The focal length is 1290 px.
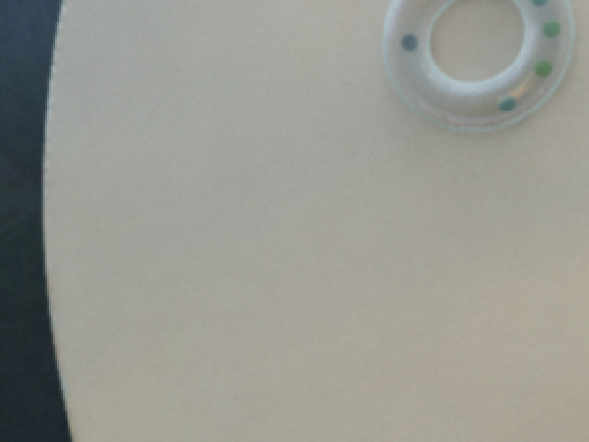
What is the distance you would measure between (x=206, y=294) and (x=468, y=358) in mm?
125

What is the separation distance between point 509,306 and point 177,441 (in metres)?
0.161

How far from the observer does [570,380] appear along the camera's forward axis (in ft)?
1.712

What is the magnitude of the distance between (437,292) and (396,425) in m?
0.059

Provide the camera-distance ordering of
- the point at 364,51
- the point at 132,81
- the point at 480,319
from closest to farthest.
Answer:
the point at 480,319 → the point at 364,51 → the point at 132,81

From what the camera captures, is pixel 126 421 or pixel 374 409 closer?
pixel 374 409

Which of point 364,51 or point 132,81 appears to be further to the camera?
point 132,81

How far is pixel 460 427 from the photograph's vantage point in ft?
1.752

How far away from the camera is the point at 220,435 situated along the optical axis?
57.1 centimetres

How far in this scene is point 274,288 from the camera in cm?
57.5

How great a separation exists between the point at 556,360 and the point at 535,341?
0.012 metres

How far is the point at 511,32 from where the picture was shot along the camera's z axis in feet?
1.833

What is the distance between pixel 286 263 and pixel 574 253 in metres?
0.128

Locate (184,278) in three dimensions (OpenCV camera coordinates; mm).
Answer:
(-50, 26, 592)

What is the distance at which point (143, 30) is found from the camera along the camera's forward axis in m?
0.625

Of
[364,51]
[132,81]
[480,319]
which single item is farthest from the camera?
[132,81]

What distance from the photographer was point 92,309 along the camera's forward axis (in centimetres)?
60.5

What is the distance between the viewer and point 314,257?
22.49 inches

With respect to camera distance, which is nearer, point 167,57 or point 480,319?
point 480,319

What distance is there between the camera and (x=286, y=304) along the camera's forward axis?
0.572 m

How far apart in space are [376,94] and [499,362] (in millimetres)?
132

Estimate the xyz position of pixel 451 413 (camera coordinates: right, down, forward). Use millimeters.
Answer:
(65, 80, 537)

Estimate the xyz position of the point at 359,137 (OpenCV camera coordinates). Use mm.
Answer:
(29, -37, 575)
